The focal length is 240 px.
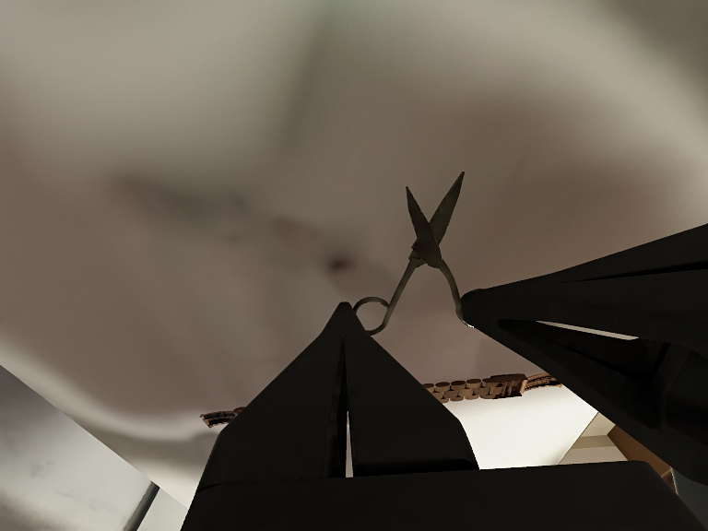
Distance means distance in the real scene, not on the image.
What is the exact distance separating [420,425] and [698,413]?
0.290ft

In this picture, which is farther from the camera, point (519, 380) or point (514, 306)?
point (519, 380)

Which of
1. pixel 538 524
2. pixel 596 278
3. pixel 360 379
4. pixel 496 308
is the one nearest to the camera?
pixel 538 524

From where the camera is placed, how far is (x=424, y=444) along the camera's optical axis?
0.039m

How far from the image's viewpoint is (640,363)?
87 mm

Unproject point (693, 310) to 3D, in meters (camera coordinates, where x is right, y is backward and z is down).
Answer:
(0.075, -0.053, 0.010)

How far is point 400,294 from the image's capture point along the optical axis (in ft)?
0.353

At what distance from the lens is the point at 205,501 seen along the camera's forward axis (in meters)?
0.034

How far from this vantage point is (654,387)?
78mm

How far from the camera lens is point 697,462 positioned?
2.65 inches

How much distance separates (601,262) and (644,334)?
2.6 centimetres

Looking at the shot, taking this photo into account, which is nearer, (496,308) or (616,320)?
(616,320)

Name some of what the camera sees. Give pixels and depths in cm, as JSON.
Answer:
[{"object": "small dark scissors", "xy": [434, 228], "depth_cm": 9.3}, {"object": "rose gold wristwatch", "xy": [469, 392], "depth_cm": 14.7}]

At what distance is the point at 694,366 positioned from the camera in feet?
0.205

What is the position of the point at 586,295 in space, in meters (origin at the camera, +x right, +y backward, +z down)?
(0.069, -0.072, 0.009)

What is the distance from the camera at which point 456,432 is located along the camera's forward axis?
4.1 centimetres

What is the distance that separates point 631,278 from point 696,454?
0.051 metres

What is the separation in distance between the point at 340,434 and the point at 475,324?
7.1 cm
